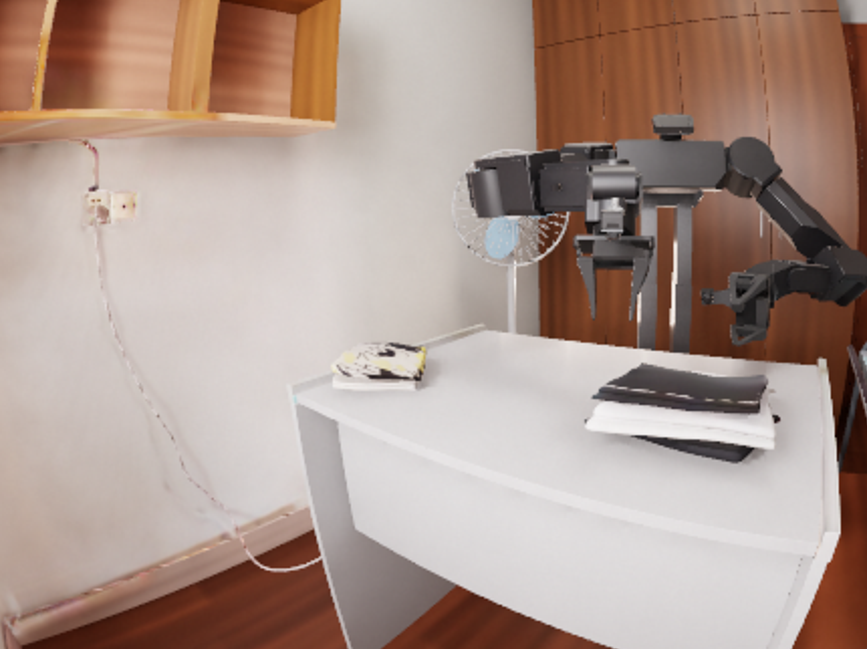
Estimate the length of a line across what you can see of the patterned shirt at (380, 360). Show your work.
Real span ≈ 15.8 cm
Endpoints: (337, 358), (425, 363)
Span in pixels = √((425 - 337)² + (363 - 358)²) = 88 px
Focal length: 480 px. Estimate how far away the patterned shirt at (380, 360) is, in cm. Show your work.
Depth = focal length · real span / span in pixels = 480 · 15.8 / 88 = 86.2 cm
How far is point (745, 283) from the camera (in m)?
0.738
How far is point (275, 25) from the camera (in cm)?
120.7
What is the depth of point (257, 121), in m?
1.002
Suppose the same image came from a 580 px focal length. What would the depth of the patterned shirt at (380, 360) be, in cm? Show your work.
Depth = focal length · real span / span in pixels = 580 · 15.8 / 88 = 104.1 cm
